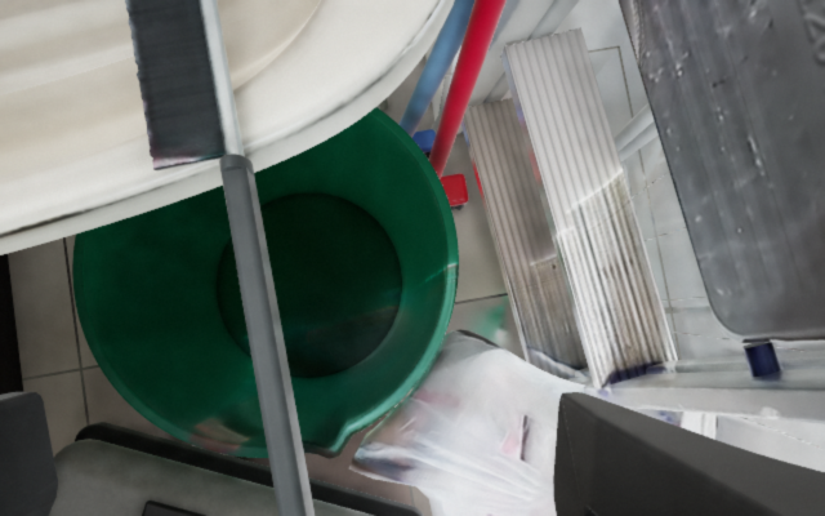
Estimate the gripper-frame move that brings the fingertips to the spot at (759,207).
20.6 centimetres to the right, 5.4 centimetres down, 31.5 centimetres forward
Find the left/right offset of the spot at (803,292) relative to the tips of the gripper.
22.2 centimetres to the right
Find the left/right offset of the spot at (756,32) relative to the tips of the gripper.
19.2 centimetres to the right
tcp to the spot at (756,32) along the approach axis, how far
31.9 centimetres
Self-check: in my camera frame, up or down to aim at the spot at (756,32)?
Up
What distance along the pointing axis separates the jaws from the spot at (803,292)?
28.4 centimetres
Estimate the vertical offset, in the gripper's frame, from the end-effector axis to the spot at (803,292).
9.3 centimetres down
